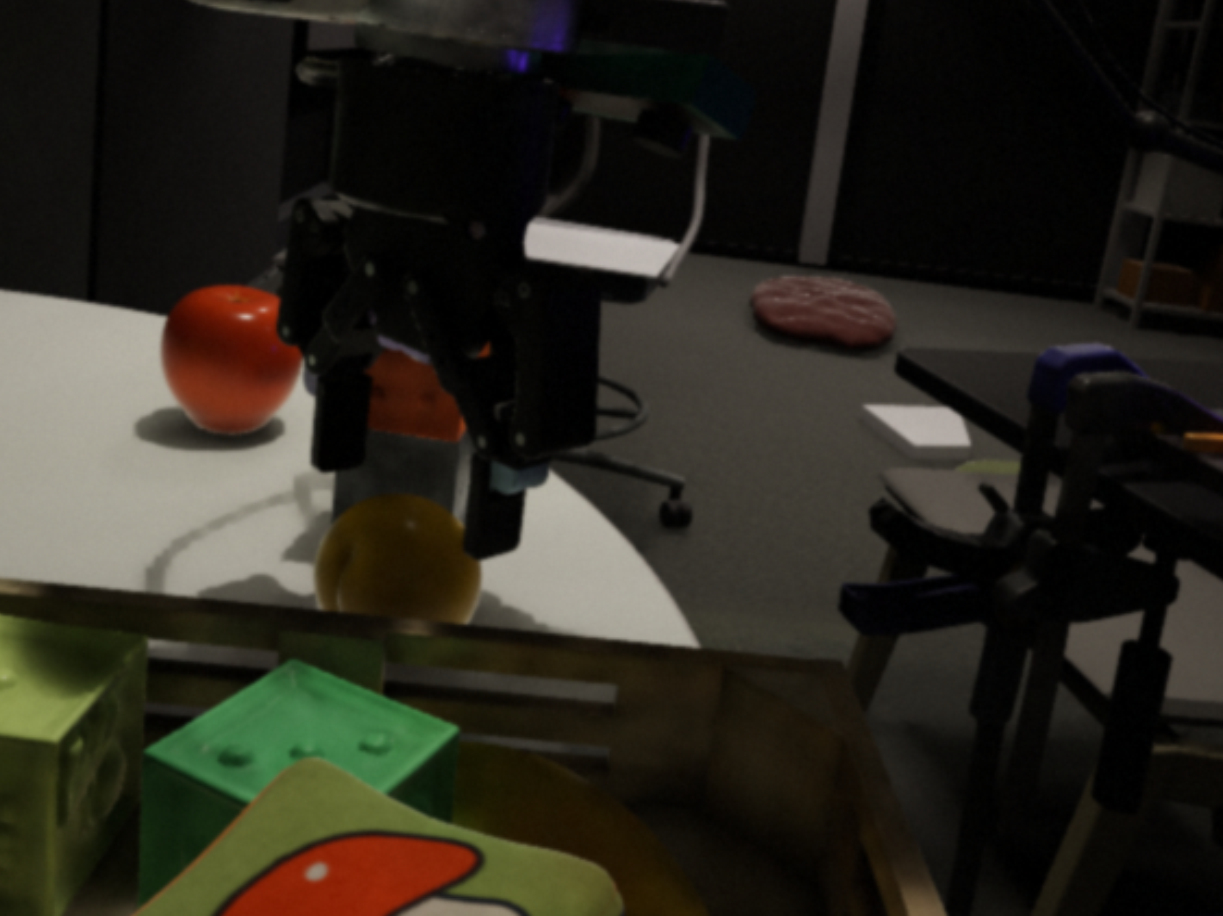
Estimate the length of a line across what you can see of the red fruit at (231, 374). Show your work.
Actual size ≈ 8.0 cm
Opposite edges: (231, 285), (231, 432)
Size in the image = 432 − 285 = 147 px
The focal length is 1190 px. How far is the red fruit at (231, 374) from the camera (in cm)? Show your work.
Distance from the camera = focal length × actual size / size in the image = 1190 × 8.0 / 147 = 64.8 cm
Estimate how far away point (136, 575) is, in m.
0.474
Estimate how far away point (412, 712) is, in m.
0.301
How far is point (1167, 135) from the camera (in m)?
0.889
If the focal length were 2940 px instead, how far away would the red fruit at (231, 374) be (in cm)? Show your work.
Distance from the camera = focal length × actual size / size in the image = 2940 × 8.0 / 147 = 160.0 cm
